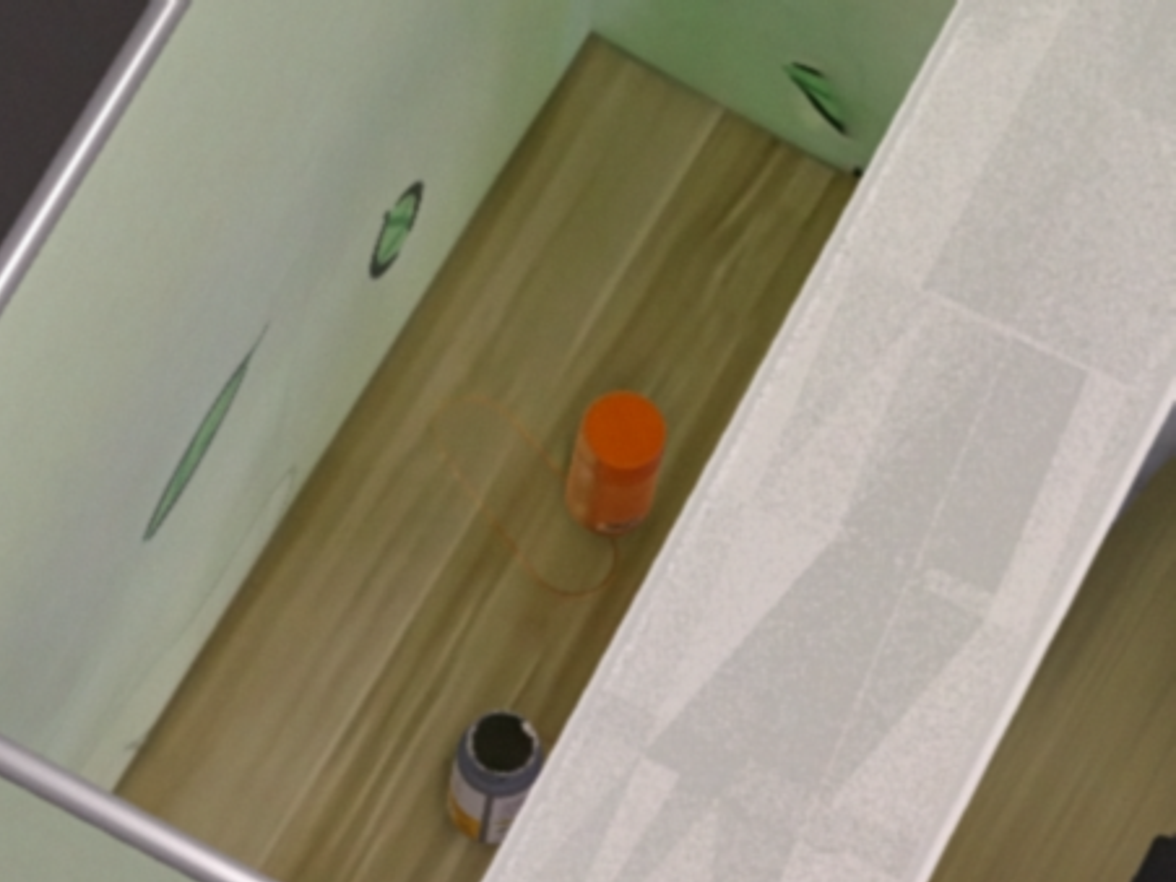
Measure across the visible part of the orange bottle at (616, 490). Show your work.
Actual span: about 5.3 cm
Opposite edges: (567, 482), (652, 496)
Span in pixels = sqrt((652 - 567)^2 + (496 - 482)^2) = 86 px
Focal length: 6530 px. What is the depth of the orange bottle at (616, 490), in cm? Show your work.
Depth = focal length * actual span / span in pixels = 6530 * 5.3 / 86 = 402.4 cm
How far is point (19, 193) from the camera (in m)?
4.878
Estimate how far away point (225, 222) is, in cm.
326.1
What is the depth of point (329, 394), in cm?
389.6
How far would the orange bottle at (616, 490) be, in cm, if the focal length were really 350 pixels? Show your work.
Depth = focal length * actual span / span in pixels = 350 * 5.3 / 86 = 21.6 cm
